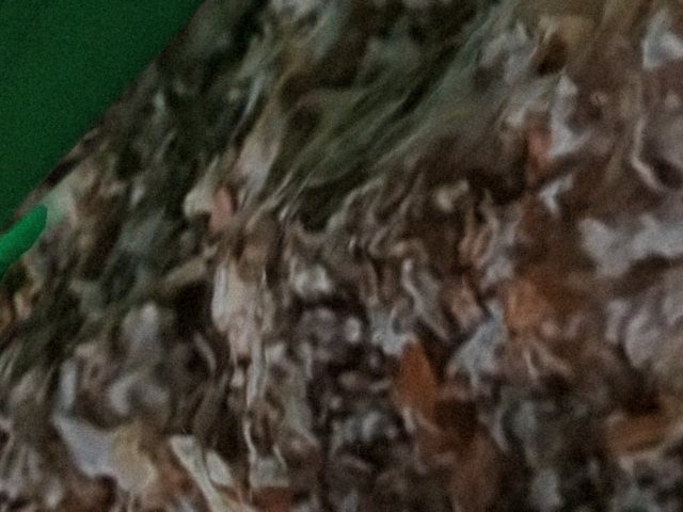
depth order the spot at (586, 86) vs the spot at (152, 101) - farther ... The spot at (152, 101).
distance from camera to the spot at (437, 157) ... 620 mm.
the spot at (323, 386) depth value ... 623 mm.
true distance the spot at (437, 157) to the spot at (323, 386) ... 49 mm.
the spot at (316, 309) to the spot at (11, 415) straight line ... 90 mm.
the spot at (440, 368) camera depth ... 604 mm.
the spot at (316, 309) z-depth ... 625 mm.
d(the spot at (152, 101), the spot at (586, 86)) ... 161 mm.
